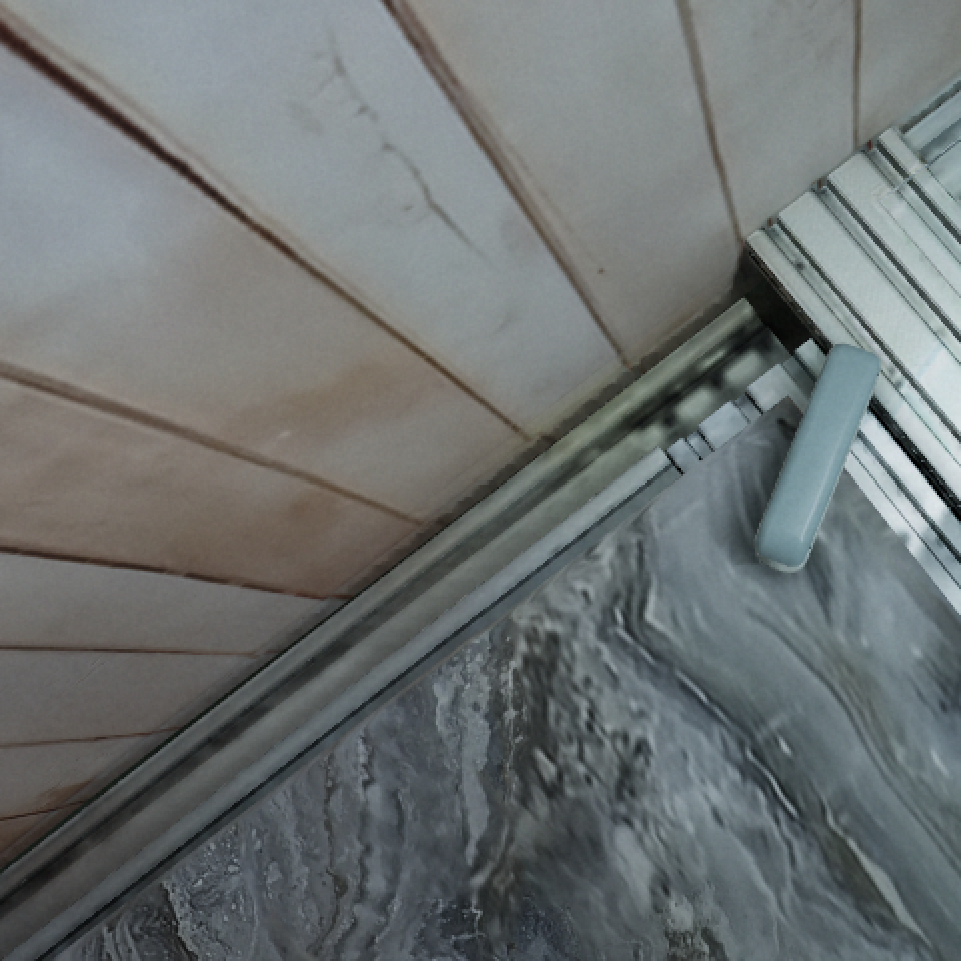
how long the pale blue stapler in real life
(Unit: centimetres) Roughly is fine. Number only. 11
distance camera the pale blue stapler
(Unit: centimetres) Roughly is fine. Number only. 60
